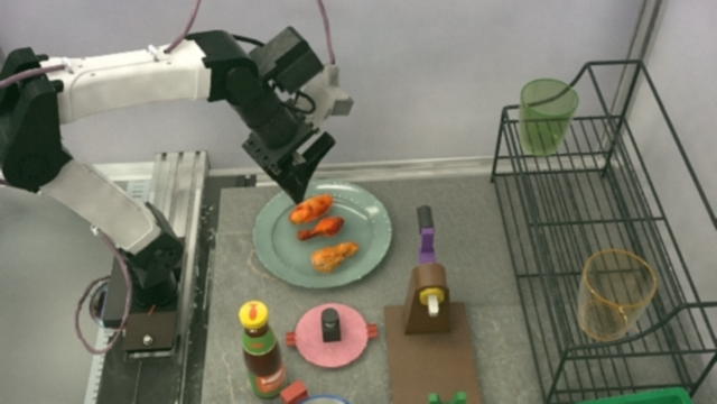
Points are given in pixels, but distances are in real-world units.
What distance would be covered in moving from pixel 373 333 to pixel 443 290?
14.6 centimetres

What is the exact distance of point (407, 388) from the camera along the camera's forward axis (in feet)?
3.435

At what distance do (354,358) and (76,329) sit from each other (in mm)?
385

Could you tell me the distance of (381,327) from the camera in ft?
3.704

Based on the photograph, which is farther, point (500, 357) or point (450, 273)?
point (450, 273)

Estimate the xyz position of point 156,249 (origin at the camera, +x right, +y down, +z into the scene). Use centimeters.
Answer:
(-27.5, 6.5, 104.1)

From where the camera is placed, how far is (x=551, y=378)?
1.069m

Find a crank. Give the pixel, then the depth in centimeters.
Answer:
(428, 257), 105.8 centimeters

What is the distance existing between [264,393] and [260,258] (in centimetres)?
23.3

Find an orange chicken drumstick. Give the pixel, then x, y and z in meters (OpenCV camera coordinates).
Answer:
(328, 227), at (-0.047, 0.040, 1.211)

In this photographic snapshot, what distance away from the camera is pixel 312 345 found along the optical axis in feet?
3.602

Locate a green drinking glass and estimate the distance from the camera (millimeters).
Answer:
(546,117), 1080 millimeters

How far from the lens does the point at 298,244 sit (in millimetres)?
1228

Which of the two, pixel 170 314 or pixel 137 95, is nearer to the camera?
pixel 137 95

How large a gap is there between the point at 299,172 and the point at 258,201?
0.260 metres

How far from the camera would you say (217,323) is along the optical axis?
1138 millimetres

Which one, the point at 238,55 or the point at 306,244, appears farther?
the point at 306,244

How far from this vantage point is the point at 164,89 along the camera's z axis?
0.886 meters

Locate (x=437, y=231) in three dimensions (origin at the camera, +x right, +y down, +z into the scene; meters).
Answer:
(0.128, 0.048, 1.246)

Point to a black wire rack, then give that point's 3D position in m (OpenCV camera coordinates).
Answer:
(641, 202), at (0.350, 0.001, 0.948)

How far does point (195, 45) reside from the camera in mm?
911
